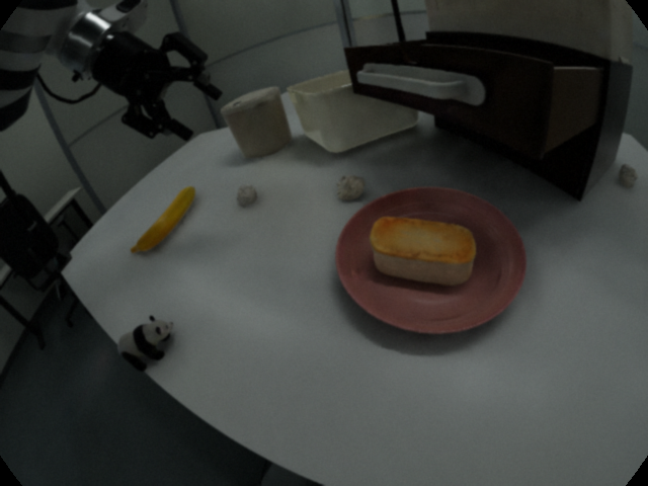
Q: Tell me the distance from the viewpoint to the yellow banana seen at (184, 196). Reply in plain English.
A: Looking through the camera, the yellow banana seen at (184, 196) is about 19 inches away.
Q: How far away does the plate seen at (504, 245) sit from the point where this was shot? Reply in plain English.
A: From the lens, the plate seen at (504, 245) is about 9 inches away.
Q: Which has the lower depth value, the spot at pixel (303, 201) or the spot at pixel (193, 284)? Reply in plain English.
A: Between the spot at pixel (303, 201) and the spot at pixel (193, 284), the one that comes first in depth is the spot at pixel (193, 284).
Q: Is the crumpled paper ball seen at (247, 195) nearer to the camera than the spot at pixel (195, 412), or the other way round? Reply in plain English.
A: From the camera's viewpoint, the closer of the spot at pixel (195, 412) and the crumpled paper ball seen at (247, 195) is the spot at pixel (195, 412).
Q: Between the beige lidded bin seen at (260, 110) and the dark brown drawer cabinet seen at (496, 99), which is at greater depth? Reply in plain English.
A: Seen from the camera, of the beige lidded bin seen at (260, 110) and the dark brown drawer cabinet seen at (496, 99) the further one is the beige lidded bin.
